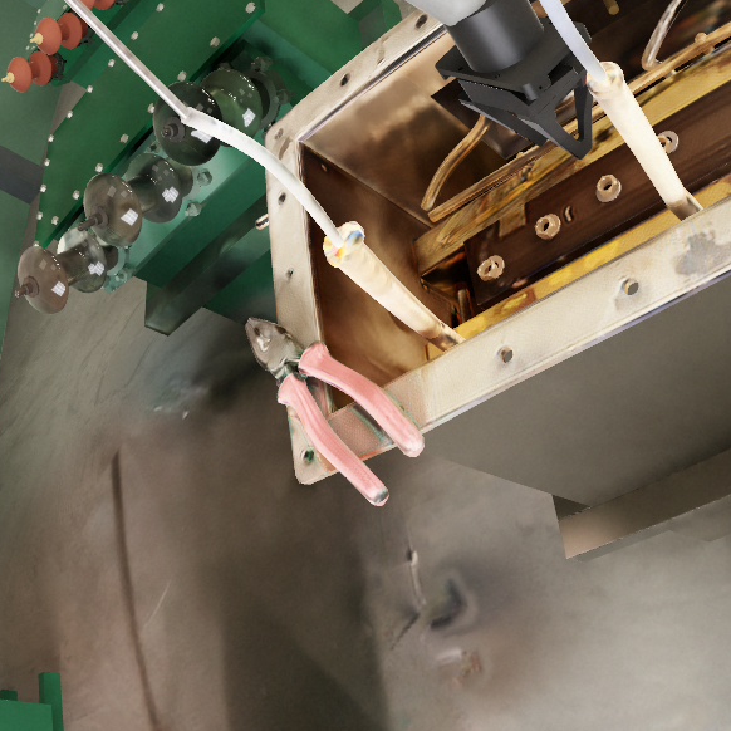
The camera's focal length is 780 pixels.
camera distance: the spot at x=643, y=59 less than the spot at x=536, y=367? no
camera distance: the spot at x=656, y=466 less than the spot at x=315, y=393? no
camera distance: the spot at x=278, y=236 less than the pink handled pliers @ x=376, y=400? no
camera distance: the spot at x=504, y=334 less than the spot at x=418, y=141? yes
Taking depth into account, what's the distance between the pink handled pliers @ x=376, y=400 and the spot at x=536, y=367 (mm)? Leave out the unit. 116
Find the real distance, not the image one, between the spot at x=656, y=466 and the spot at x=418, y=141. Measure in mm. Leave out the unit. 402
What's the length of the vector from the spot at x=643, y=59 to the spot at x=315, y=393 (mm)? Leave out the unit. 382
How far is the spot at x=504, y=334 away from the spot at x=278, y=236 (mm)? Leave out the unit. 274
